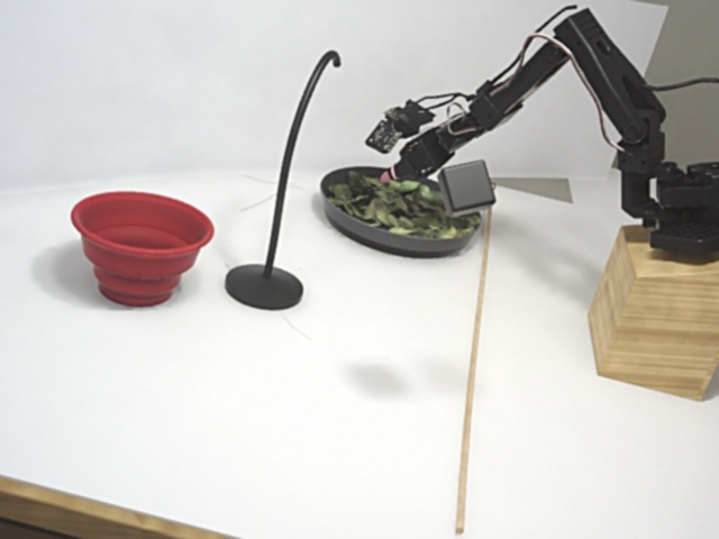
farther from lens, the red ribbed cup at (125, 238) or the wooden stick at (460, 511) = red ribbed cup
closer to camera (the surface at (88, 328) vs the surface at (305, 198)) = surface at (88, 328)
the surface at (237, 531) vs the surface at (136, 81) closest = surface at (237, 531)
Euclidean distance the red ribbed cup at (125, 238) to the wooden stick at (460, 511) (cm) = 44.5
